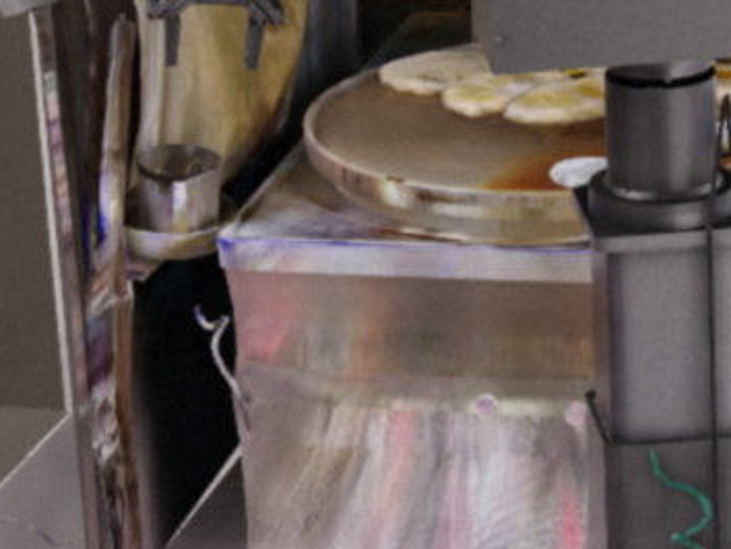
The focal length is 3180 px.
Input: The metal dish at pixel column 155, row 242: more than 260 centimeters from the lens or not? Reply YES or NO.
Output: YES.
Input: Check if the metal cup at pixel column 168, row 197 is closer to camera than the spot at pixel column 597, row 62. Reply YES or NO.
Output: NO.
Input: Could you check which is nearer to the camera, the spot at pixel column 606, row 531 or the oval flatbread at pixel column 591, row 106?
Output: The spot at pixel column 606, row 531.
